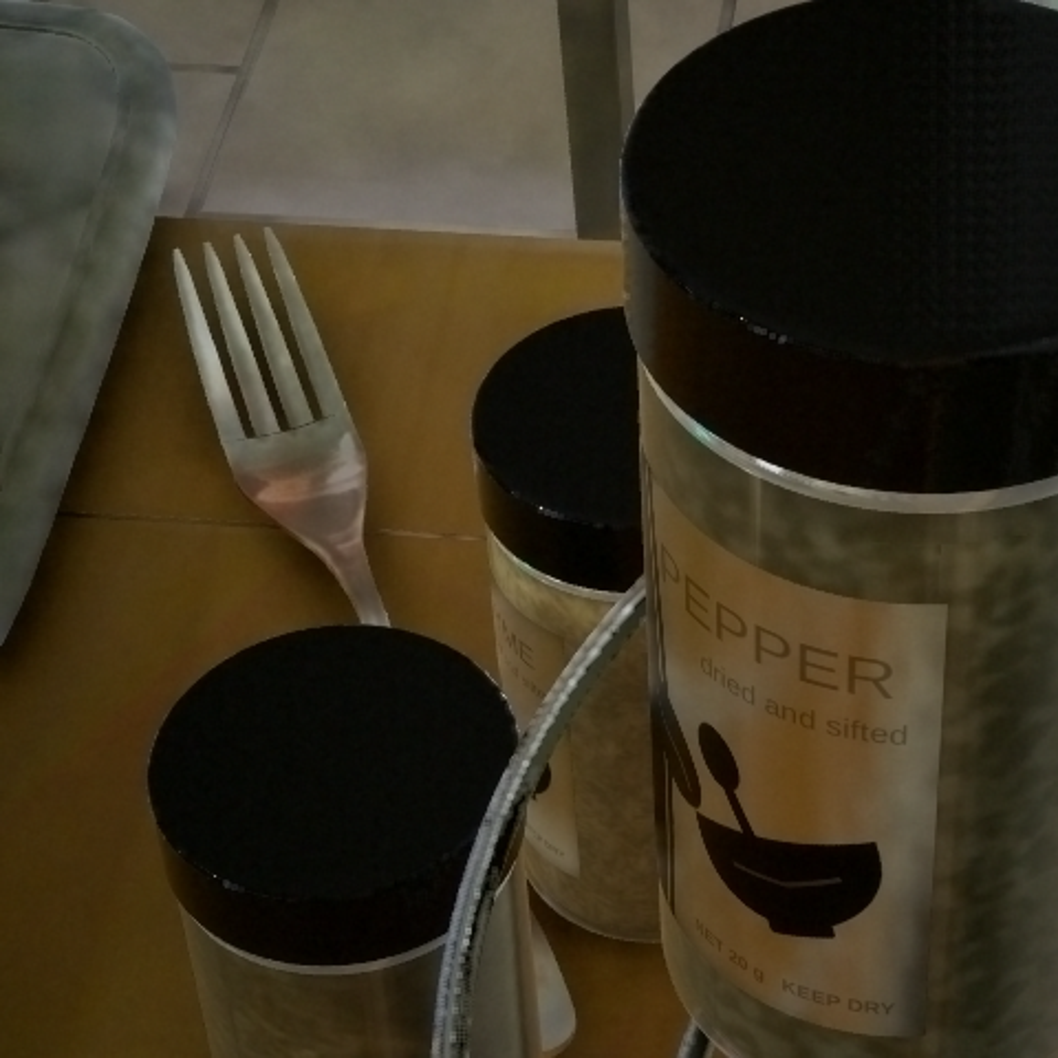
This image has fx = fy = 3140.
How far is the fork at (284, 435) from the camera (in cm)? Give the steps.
True span ≈ 2.3 cm
Endpoints: (227, 459), (347, 410)
Span in pixels = √((347 - 227)² + (459 - 410)²) = 130 px
Distance from the camera = focal length × true span / span in pixels = 3140 × 2.3 / 130 = 55.6 cm
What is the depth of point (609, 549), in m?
0.41
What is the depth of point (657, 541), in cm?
24.1
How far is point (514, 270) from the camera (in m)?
0.58
